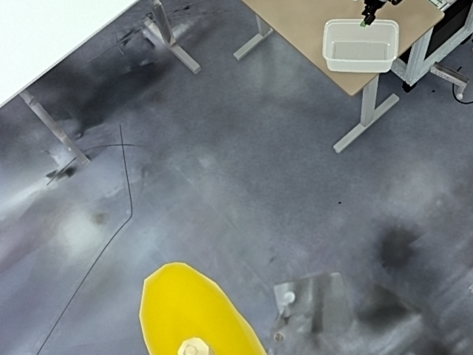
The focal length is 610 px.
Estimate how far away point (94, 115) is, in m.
3.874
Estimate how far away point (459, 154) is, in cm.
355.3
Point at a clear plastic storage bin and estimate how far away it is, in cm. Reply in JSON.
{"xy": [352, 55], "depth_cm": 280.8}
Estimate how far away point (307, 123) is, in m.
3.709
